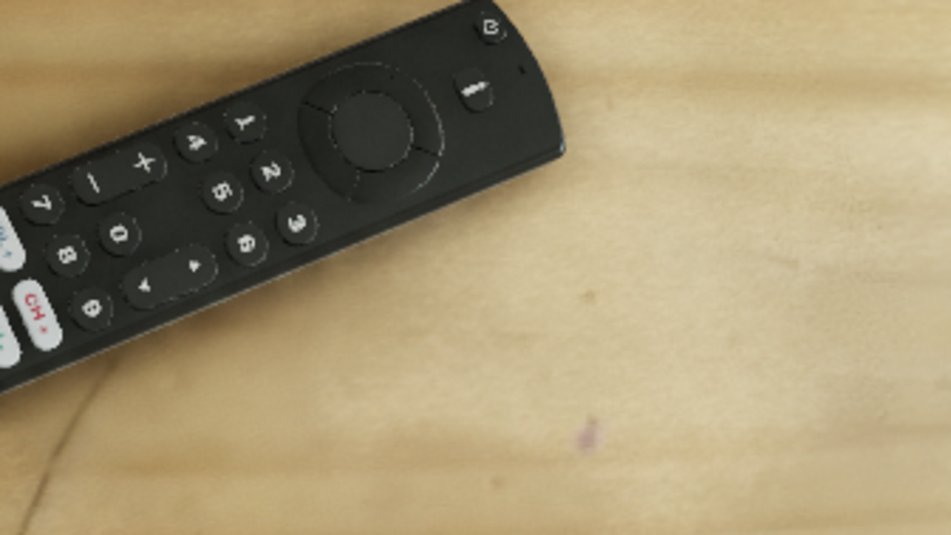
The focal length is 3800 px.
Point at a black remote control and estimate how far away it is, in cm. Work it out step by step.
Location: (468, 91)
Edges: (142, 127), (213, 305)
Size in pixels = sqrt((213 - 142)^2 + (305 - 127)^2) = 192 px
Physical size: about 3.8 cm
Distance = focal length * physical size / size in pixels = 3800 * 3.8 / 192 = 75.2 cm
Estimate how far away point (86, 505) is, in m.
0.727
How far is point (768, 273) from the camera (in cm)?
78.0
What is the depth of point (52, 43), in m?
0.750
